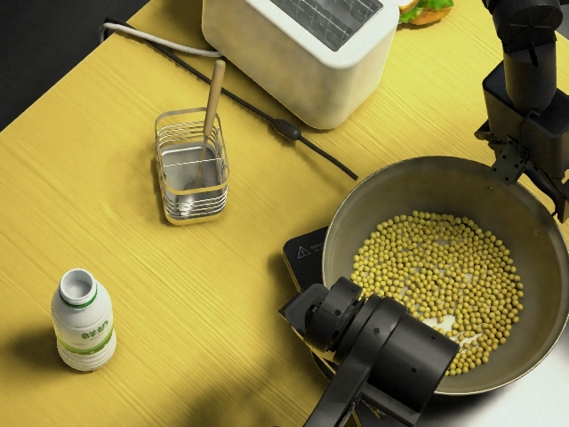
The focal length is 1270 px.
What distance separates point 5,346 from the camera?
1388mm

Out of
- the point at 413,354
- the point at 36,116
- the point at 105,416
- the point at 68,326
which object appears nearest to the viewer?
the point at 413,354

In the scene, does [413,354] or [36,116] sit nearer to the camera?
[413,354]

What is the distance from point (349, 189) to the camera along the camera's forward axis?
4.933 feet

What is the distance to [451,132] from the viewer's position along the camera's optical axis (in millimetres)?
1548

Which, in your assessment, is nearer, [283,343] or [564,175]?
[564,175]

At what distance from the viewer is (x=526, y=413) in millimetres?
1359

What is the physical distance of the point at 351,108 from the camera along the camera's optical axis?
1517mm

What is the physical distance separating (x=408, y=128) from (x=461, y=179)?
0.536 feet

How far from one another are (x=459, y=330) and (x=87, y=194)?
17.86 inches

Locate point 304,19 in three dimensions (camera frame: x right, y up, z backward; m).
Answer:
(0.023, 0.226, -1.471)

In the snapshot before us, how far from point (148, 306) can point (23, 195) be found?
199 mm

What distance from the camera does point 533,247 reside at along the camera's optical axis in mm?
1397

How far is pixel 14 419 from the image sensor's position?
135.6cm

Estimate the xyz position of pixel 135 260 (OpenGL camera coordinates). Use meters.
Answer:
(-0.170, -0.053, -1.443)

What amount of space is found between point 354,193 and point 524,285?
0.727ft

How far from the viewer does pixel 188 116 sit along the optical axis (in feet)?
5.00

